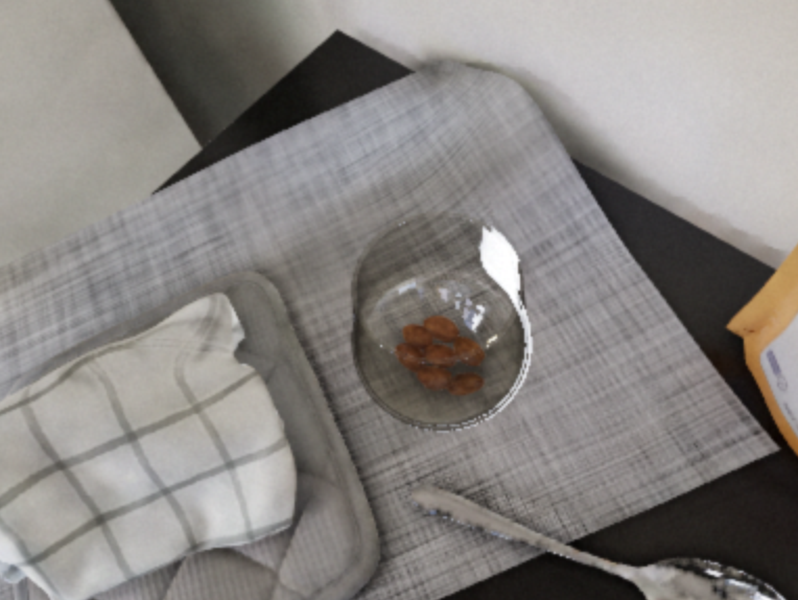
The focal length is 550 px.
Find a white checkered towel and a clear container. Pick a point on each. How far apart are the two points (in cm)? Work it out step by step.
White checkered towel: at (118, 467), depth: about 26.7 cm
Clear container: at (423, 264), depth: about 30.0 cm
Difference in the image plane: about 18.6 cm
Depth difference = 30.0 - 26.7 = 3.3 cm
Straight-line distance = sqrt(difference in the image plane^2 + depth difference^2) = sqrt(18.6^2 + 3.3^2) = 18.9 cm
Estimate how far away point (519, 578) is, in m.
0.271
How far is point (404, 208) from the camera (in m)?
0.370
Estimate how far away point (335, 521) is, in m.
0.288
